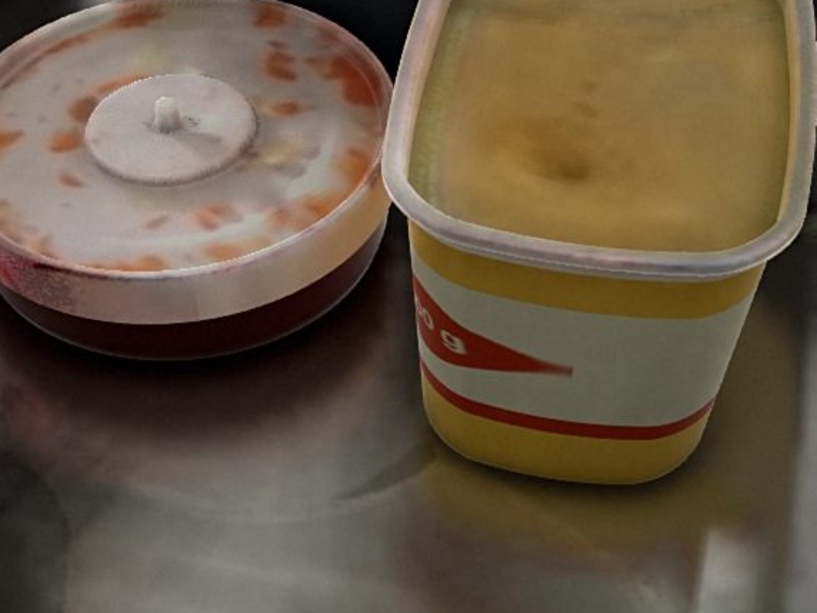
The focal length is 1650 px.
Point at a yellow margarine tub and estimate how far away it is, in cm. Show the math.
Location: (567, 176)
Opposite edges: (381, 172), (802, 225)
Size in the image = sqrt((802 - 381)^2 + (225 - 172)^2) = 424 px
Real size ≈ 8.5 cm
Distance from the camera = focal length * real size / size in the image = 1650 * 8.5 / 424 = 33.1 cm
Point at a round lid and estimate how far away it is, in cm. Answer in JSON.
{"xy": [279, 206], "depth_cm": 41.3}
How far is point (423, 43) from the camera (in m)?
0.378
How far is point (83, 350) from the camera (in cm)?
42.8
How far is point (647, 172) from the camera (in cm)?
35.4
